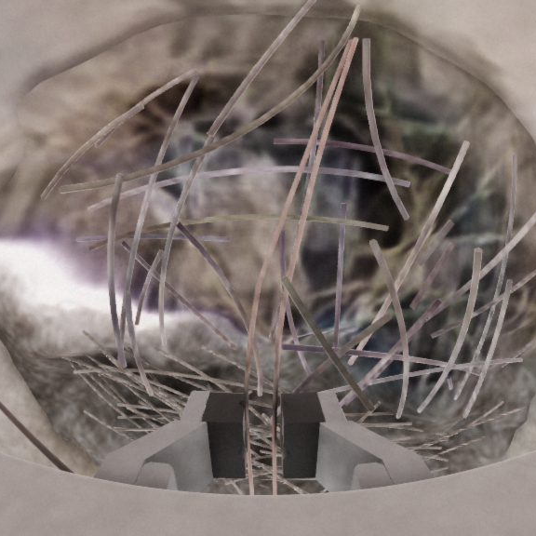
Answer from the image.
Prompt: Please give the three-axis offset from the jaws to the wire at (283, 168). Give it in inches. Answer in a sentence.
Response: To bring the fingertips to the wire at (283, 168), the gripper must move 0.3 in to the right, 2.6 in up and 0.4 in forward.

